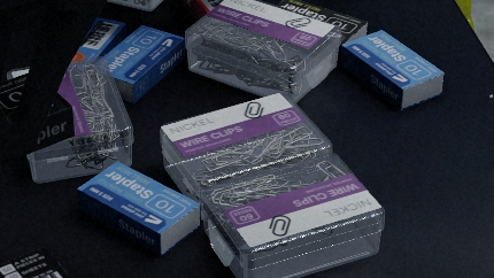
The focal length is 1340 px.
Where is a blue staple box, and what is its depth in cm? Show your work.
Location: (155, 221)
Edges: (90, 180), (188, 234)
Span in pixels = √((188 - 90)² + (234 - 180)²) = 112 px
Physical span ≈ 5.3 cm
Distance from the camera = focal length × physical span / span in pixels = 1340 × 5.3 / 112 = 63.4 cm
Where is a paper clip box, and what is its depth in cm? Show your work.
Location: (186, 155)
Edges: (166, 170), (306, 115)
Span in pixels = √((306 - 166)² + (170 - 115)²) = 150 px
Physical span ≈ 7.1 cm
Distance from the camera = focal length × physical span / span in pixels = 1340 × 7.1 / 150 = 63.4 cm
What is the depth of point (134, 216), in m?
0.593
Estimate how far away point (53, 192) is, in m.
0.629
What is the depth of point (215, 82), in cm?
70.1
